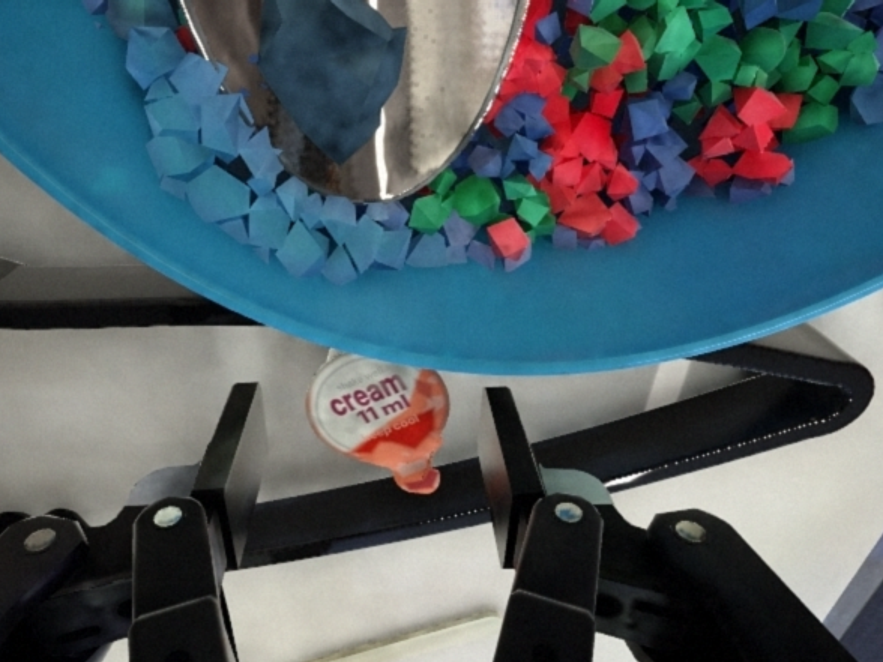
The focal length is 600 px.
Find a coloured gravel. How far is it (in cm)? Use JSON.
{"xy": [604, 56], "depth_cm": 8.3}
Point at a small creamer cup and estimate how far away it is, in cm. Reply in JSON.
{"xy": [349, 398], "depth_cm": 14.2}
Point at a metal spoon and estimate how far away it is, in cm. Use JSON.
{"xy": [470, 72], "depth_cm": 8.6}
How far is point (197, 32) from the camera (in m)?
0.08
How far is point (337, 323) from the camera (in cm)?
8.9
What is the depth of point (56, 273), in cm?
13.9
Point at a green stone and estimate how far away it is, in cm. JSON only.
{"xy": [754, 51], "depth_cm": 8.6}
